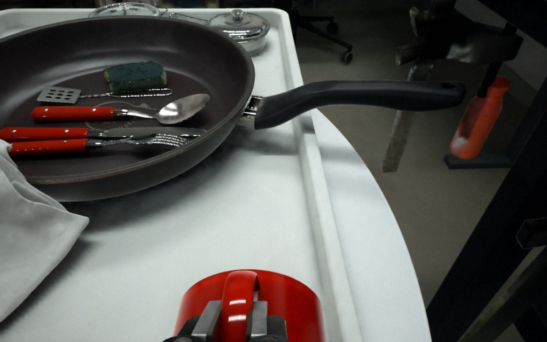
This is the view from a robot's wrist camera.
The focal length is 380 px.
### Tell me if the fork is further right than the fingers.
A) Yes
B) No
B) No

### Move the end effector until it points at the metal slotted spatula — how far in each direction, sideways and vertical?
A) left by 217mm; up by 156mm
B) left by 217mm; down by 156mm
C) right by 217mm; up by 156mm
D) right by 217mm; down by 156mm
A) left by 217mm; up by 156mm

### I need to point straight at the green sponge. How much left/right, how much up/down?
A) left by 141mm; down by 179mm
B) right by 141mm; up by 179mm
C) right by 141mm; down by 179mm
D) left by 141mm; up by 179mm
D) left by 141mm; up by 179mm

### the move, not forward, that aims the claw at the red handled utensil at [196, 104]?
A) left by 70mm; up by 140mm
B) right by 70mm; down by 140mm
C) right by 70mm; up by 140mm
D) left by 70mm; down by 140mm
A) left by 70mm; up by 140mm

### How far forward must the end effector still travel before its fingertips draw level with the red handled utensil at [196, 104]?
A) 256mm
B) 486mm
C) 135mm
A) 256mm

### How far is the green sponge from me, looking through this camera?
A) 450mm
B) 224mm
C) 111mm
A) 450mm

